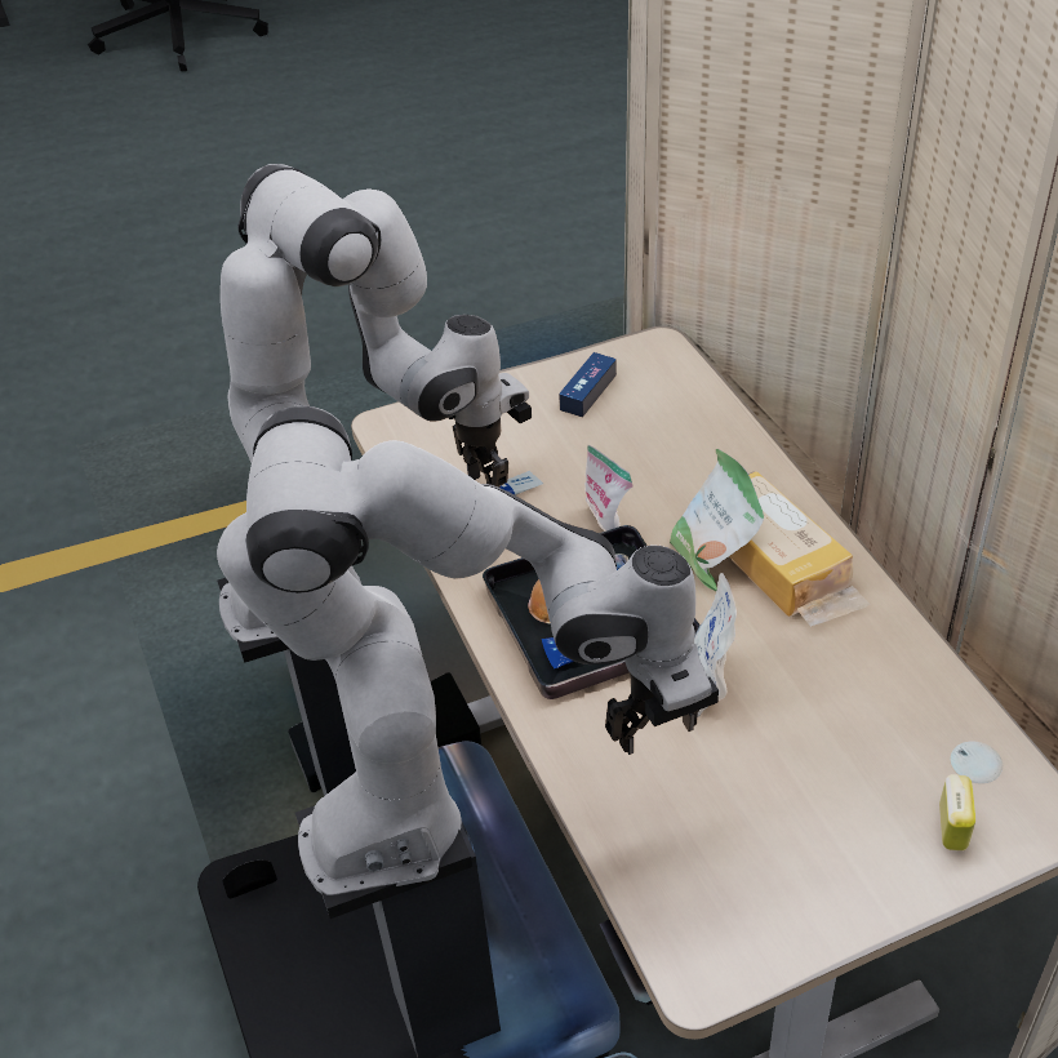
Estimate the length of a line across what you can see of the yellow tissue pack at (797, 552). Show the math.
Actual span ≈ 14.3 cm
Edges: (764, 591), (820, 527)
Apparent span = √((820 − 764)² + (591 − 527)²) = 85 px
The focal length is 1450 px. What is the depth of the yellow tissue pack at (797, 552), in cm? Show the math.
Distance = focal length × actual span ÷ apparent span = 1450 × 14.3 ÷ 85 = 243.9 cm
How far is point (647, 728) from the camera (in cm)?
218.4
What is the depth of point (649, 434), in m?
2.664
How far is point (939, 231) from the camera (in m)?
2.426
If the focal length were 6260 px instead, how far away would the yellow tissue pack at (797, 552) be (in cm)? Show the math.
Distance = focal length × actual span ÷ apparent span = 6260 × 14.3 ÷ 85 = 1053.2 cm
